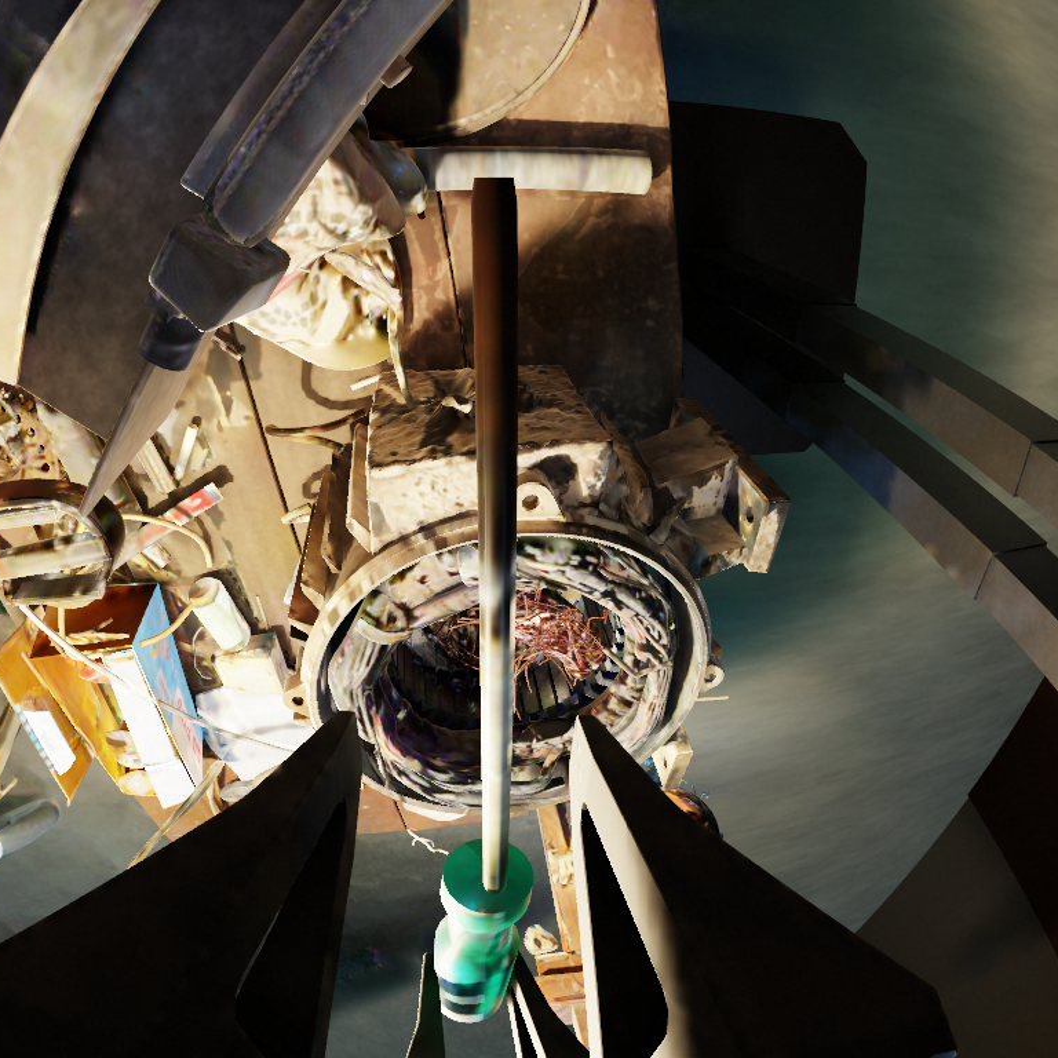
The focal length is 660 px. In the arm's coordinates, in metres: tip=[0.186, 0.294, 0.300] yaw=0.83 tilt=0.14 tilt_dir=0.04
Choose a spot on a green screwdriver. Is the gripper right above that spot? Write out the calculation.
Green screwdriver: at (480, 872)
Going straight down, the gripper lands at: (424, 288)
Gap right in the picture ~ 0.005 m
Gap up in the picture ~ -0.073 m
Picture right, in the arm's axes = (cos(yaw), sin(yaw)) = (cos(0.83), sin(0.83)) = (0.675, 0.738)
Picture up, in the arm's axes = (-sin(yaw), cos(yaw)) = (-0.738, 0.675)
Move = gap right * picture right + gap up * picture up = 0.005 * (0.675, 0.738) + (-0.073) * (-0.738, 0.675) = (0.057, -0.046) m
Goal = tip + move = (0.186, 0.294) + (0.057, -0.046) = (0.243, 0.248) m
Distance to move = sqrt(0.057**2 + (-0.046)**2) = 0.073 m
Lined up (within 0.02 m)? 0.073 >= 0.02, so no
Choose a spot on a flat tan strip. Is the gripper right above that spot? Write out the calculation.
Flat tan strip: at (42, 134)
Going straight down, the gripper lands at: (424, 288)
Gap right in the picture ~ -0.089 m
Gap up in the picture ~ 0.107 m
Picture right, in the arm's axes = (cos(yaw), sin(yaw)) = (cos(0.83), sin(0.83)) = (0.675, 0.738)
Picture up, in the arm's axes = (-sin(yaw), cos(yaw)) = (-0.738, 0.675)
Move = gap right * picture right + gap up * picture up = -0.089 * (0.675, 0.738) + 0.107 * (-0.738, 0.675) = (-0.139, 0.007) m
Goal = tip + move = (0.186, 0.294) + (-0.139, 0.007) = (0.047, 0.301) m
Distance to move = sqrt((-0.139)**2 + 0.007**2) = 0.139 m
Lined up (within 0.02 m)? 0.139 >= 0.02, so no
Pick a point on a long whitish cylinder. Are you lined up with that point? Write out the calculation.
Long whitish cylinder: at (616, 174)
Going straight down, the gripper lands at: (424, 288)
Gap right in the picture ~ 0.116 m
Gap up in the picture ~ 0.080 m
Picture right, in the arm's axes = (cos(yaw), sin(yaw)) = (cos(0.83), sin(0.83)) = (0.675, 0.738)
Picture up, in the arm's axes = (-sin(yaw), cos(yaw)) = (-0.738, 0.675)
Move = gap right * picture right + gap up * picture up = 0.116 * (0.675, 0.738) + 0.080 * (-0.738, 0.675) = (0.019, 0.140) m
Goal = tip + move = (0.186, 0.294) + (0.019, 0.140) = (0.205, 0.434) m
Distance to move = sqrt(0.019**2 + 0.140**2) = 0.141 m
Lined up (within 0.02 m)? 0.141 >= 0.02, so no
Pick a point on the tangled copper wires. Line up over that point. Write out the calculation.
Tangled copper wires: at (558, 621)
Going straight down, the gripper lands at: (424, 288)
Gap right in the picture ~ 0.080 m
Gap up in the picture ~ -0.196 m
Picture right, in the arm's axes = (cos(yaw), sin(yaw)) = (cos(0.83), sin(0.83)) = (0.675, 0.738)
Picture up, in the arm's axes = (-sin(yaw), cos(yaw)) = (-0.738, 0.675)
Move = gap right * picture right + gap up * picture up = 0.080 * (0.675, 0.738) + (-0.196) * (-0.738, 0.675) = (0.199, -0.073) m
Goal = tip + move = (0.186, 0.294) + (0.199, -0.073) = (0.385, 0.221) m
Distance to move = sqrt(0.199**2 + (-0.073)**2) = 0.212 m
Lined up already (within 0.02 m)? 0.212 >= 0.02, so no
